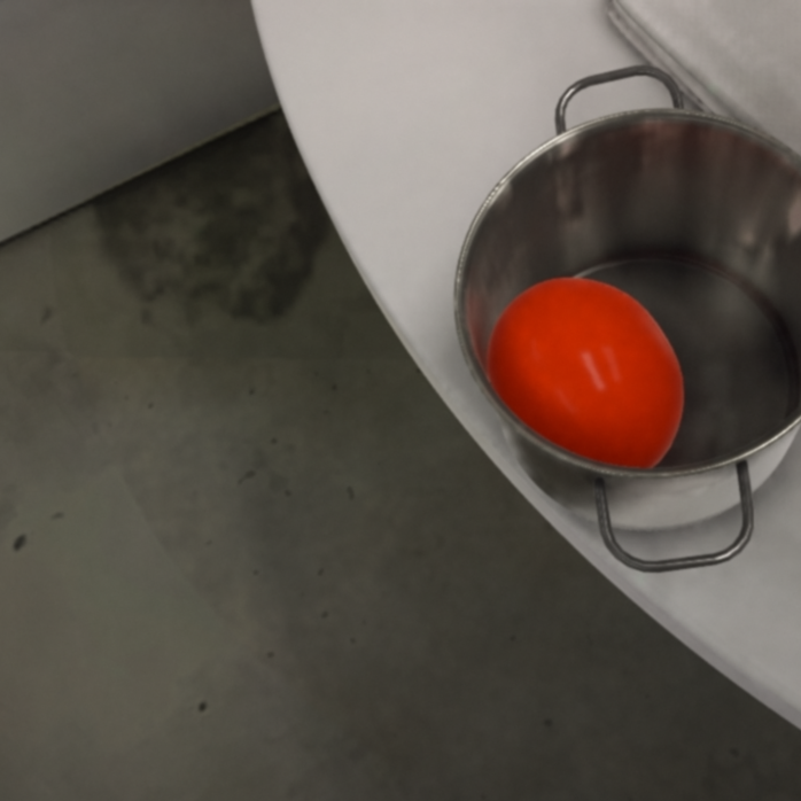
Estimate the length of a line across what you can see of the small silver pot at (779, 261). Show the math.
Real span ≈ 10.4 cm
Edge pixels: (544, 492), (760, 130)
Span in pixels = √((760 - 544)² + (492 - 130)²) = 422 px
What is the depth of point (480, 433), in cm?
29.9
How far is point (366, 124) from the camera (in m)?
0.33
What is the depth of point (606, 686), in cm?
94.0
